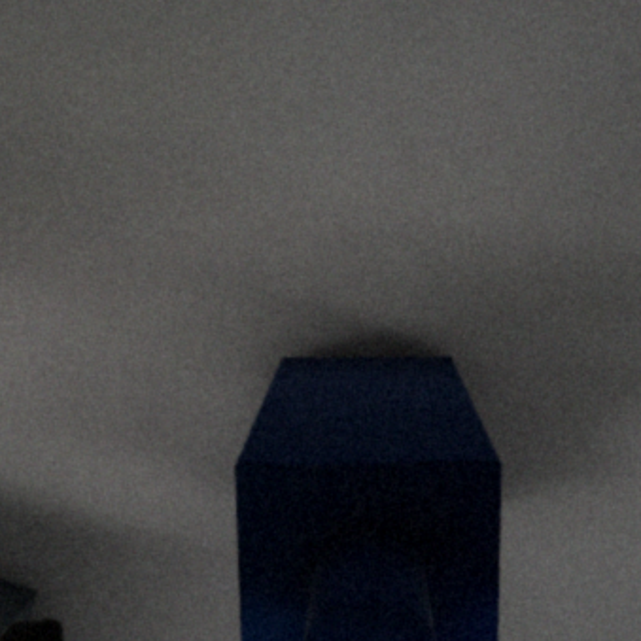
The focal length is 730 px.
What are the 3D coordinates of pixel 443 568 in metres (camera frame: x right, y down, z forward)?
(0.021, 0.042, 0.125)

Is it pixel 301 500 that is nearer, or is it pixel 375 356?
pixel 301 500

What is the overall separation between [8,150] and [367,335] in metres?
0.101

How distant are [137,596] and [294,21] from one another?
158 millimetres

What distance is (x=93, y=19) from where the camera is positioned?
178 mm

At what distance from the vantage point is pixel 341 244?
0.185 m

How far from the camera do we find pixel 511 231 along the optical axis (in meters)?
0.182

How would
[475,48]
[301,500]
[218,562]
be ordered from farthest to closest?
1. [218,562]
2. [475,48]
3. [301,500]

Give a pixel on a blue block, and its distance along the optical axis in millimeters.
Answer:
(390, 602), 107 millimeters

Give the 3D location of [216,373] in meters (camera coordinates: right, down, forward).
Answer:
(-0.027, 0.013, 0.194)

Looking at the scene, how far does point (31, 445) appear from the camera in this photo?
0.201m

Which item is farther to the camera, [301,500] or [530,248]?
[530,248]

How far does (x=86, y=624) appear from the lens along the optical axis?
8.30 inches

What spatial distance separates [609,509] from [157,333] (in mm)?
129

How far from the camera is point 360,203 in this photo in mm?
183

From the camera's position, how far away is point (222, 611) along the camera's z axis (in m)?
0.208

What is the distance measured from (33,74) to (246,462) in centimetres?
11.7

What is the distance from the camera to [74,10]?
177 millimetres
